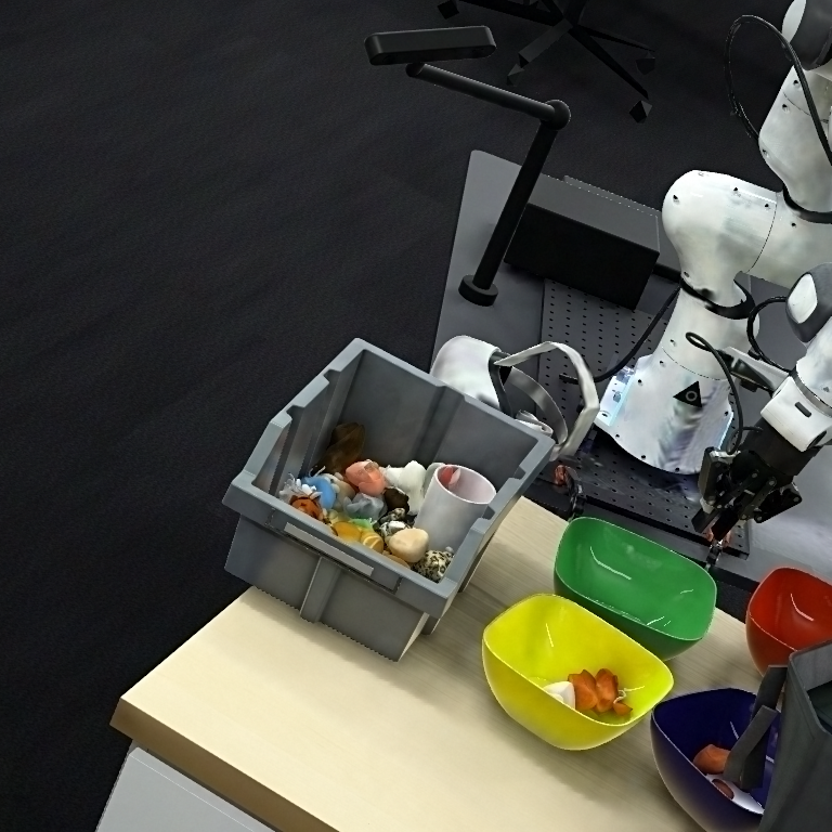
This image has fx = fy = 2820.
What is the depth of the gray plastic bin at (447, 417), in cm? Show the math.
Physical size ≈ 27.9 cm
Edge pixels: (266, 427), (479, 562)
Apparent size = sqrt((479 - 266)^2 + (562 - 427)^2) = 252 px
Distance from the camera = focal length * physical size / apparent size = 2820 * 27.9 / 252 = 312.2 cm
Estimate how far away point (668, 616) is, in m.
3.377
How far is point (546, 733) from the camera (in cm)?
306.6
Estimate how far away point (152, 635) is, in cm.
457.4
